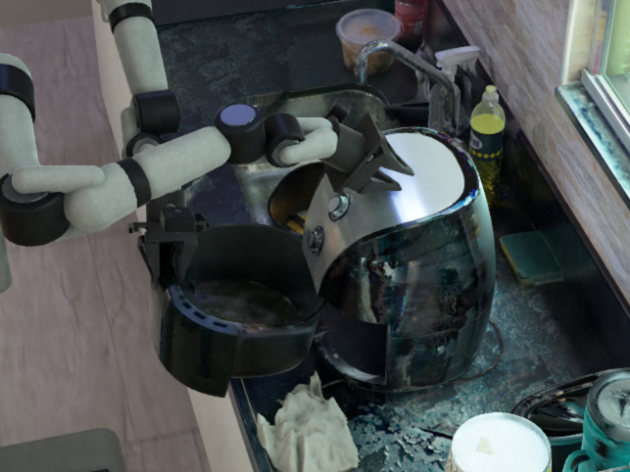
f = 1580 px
Point <375, 240> to the grey cloth at pixel <299, 441>, how far? About 1.0 feet
Can you tell how far point <309, 230> is from the camera? About 7.5 feet
which is deeper point <448, 229> or point <396, 52> Point <396, 52>
Depth to the grey cloth at pixel <299, 441>, please. About 7.3 feet
Please report the distance between the lens and point <292, 120>. About 6.8 feet
how far apart point <396, 52> and point <600, 393> About 2.6 feet
Point <600, 393> is how far from the camera? About 6.6 feet
